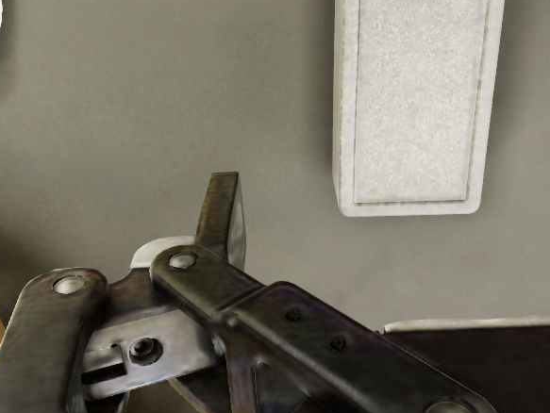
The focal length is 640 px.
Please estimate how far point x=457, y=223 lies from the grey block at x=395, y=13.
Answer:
4.0 inches
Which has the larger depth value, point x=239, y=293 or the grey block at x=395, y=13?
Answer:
The grey block at x=395, y=13
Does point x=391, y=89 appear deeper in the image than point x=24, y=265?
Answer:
No
